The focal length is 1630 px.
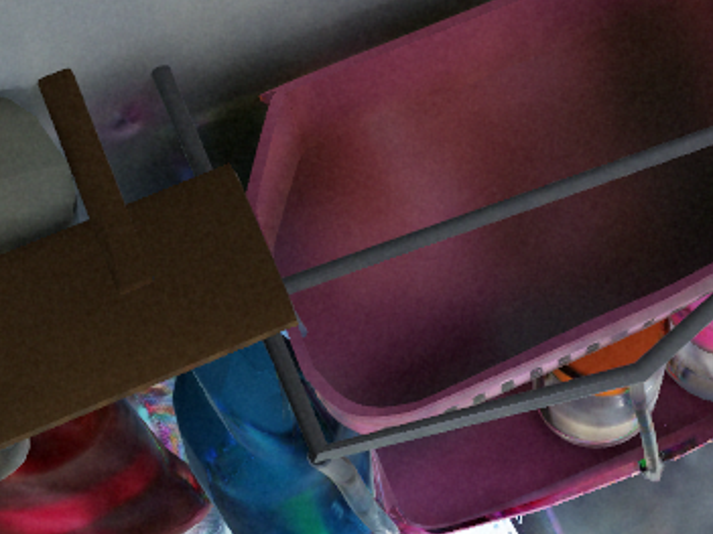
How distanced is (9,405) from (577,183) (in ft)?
1.068

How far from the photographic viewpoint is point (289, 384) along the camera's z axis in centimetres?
87.2

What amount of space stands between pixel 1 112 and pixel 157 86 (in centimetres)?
9.4

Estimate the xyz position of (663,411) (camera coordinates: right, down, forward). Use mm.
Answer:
(210, 99, 1110)

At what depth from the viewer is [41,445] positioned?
96.8 centimetres

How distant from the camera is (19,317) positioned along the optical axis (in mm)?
863

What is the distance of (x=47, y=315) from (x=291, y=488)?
0.192m

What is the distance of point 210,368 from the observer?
2.991ft

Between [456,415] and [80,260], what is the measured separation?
214 mm

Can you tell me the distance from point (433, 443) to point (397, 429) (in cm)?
25.8

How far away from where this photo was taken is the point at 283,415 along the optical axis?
0.897m

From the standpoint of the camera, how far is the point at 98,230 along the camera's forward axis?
874 millimetres

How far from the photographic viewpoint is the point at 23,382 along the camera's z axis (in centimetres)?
85.0

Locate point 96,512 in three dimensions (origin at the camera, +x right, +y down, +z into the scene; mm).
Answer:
(-166, 157, 1062)

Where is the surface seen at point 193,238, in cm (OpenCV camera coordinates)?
(-8.6, -1.5, 87.2)

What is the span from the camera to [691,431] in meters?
1.085

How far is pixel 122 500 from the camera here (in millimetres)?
1064
